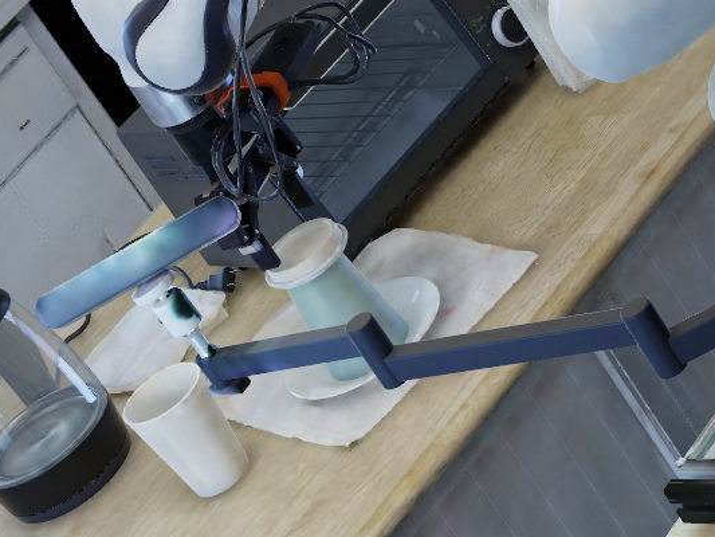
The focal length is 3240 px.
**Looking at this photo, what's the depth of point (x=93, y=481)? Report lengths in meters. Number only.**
3.17

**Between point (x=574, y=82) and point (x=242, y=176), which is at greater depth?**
point (x=574, y=82)

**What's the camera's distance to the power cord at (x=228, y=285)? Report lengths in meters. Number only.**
3.36

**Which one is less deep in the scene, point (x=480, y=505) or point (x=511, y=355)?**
point (x=511, y=355)

